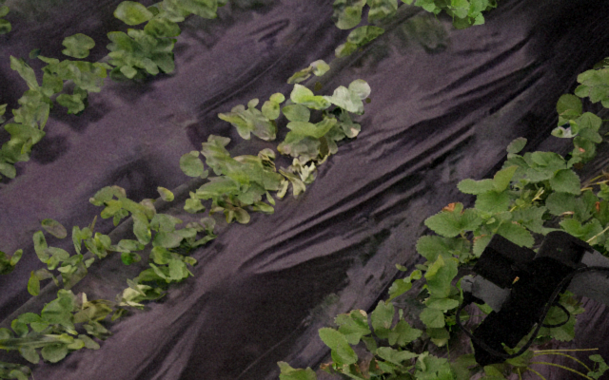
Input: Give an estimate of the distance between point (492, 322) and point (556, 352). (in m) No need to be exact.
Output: Somewhere around 0.5m.
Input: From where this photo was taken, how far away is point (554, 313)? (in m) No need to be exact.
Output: About 2.4m from the camera.
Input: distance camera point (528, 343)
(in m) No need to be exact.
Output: I'd estimate 1.7m.
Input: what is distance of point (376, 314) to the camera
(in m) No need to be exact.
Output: That's 2.3m.
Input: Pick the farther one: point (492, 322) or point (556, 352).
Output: Point (556, 352) is more distant.
